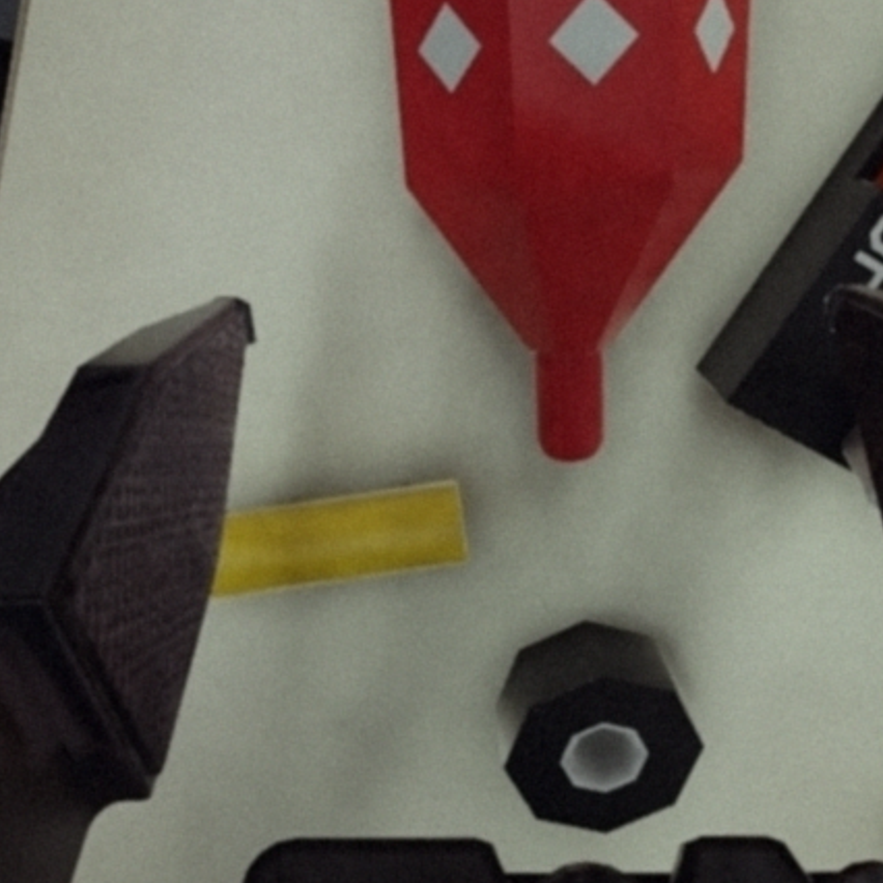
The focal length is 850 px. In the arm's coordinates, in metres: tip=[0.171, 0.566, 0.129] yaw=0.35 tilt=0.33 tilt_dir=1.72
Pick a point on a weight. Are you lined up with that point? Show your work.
Weight: at (587, 763)
Spot straight below the gripper: (504, 267)
Gap right in the image ≈ 0.022 m
Gap up in the image ≈ -0.129 m
Image right, in the arm's axes = (cos(yaw), sin(yaw)) = (cos(0.35), sin(0.35)) = (0.939, 0.343)
Image up, in the arm's axes = (-sin(yaw), cos(yaw)) = (-0.343, 0.939)
Move = gap right × image right + gap up × image up = 0.022 × (0.939, 0.343) + (-0.129) × (-0.343, 0.939) = (0.065, -0.114) m
Goal = tip + move = (0.171, 0.566) + (0.065, -0.114) = (0.236, 0.452) m
Distance to move = √(0.065² + (-0.114)²) = 0.131 m
Lined up (within 0.02 m)? 0.131 ≥ 0.02, so no
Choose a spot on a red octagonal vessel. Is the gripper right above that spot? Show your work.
Red octagonal vessel: at (535, 139)
Spot straight below the gripper: (504, 267)
Gap right in the image ≈ 0.003 m
Gap up in the image ≈ 0.021 m
Image right, in the arm's axes = (cos(yaw), sin(yaw)) = (cos(0.35), sin(0.35)) = (0.939, 0.343)
Image up, in the arm's axes = (-sin(yaw), cos(yaw)) = (-0.343, 0.939)
Move = gap right × image right + gap up × image up = 0.003 × (0.939, 0.343) + 0.021 × (-0.343, 0.939) = (-0.004, 0.021) m
Goal = tip + move = (0.171, 0.566) + (-0.004, 0.021) = (0.167, 0.587) m
Distance to move = √((-0.004)² + 0.021²) = 0.021 m
Lined up (within 0.02 m)? 0.021 ≥ 0.02, so no
